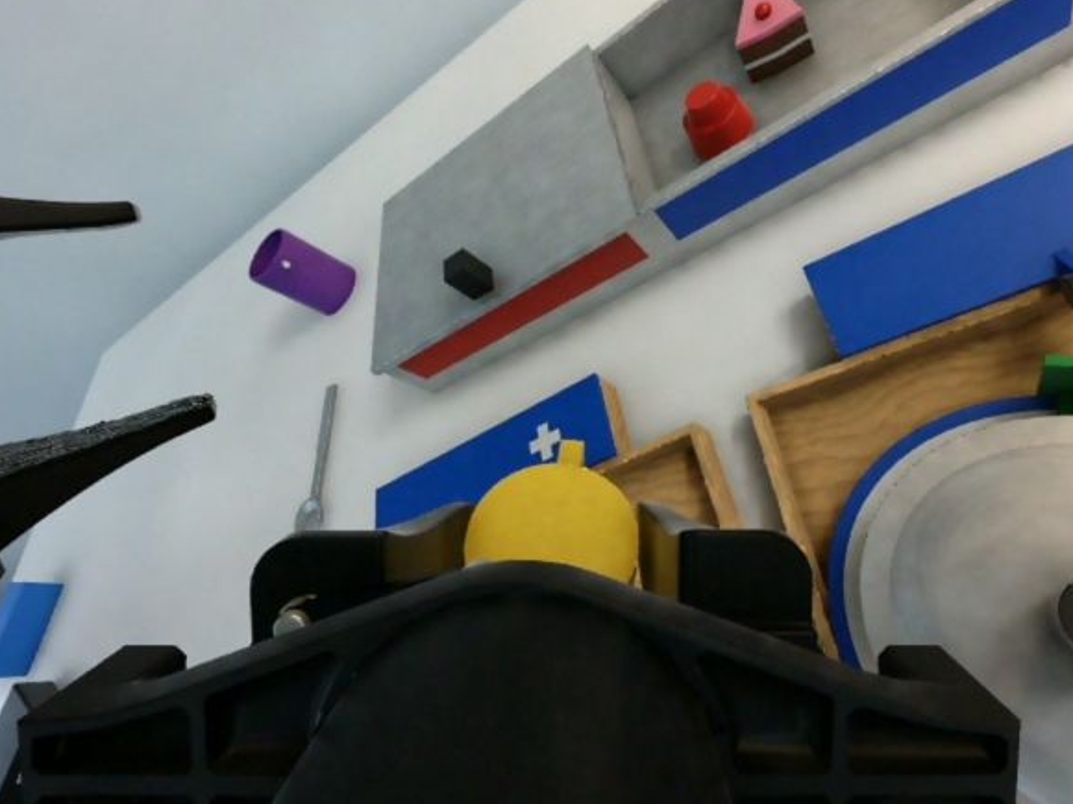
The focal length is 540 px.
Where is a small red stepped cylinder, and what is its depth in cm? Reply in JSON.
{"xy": [705, 128], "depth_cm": 26.9}
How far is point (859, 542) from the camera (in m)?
0.175
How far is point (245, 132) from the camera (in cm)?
58.1
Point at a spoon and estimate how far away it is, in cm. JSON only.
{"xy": [309, 516], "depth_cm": 37.8}
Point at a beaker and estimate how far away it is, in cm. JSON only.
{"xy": [280, 259], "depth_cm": 42.5}
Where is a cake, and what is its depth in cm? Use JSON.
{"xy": [776, 19], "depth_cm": 25.7}
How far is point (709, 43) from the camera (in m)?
0.315
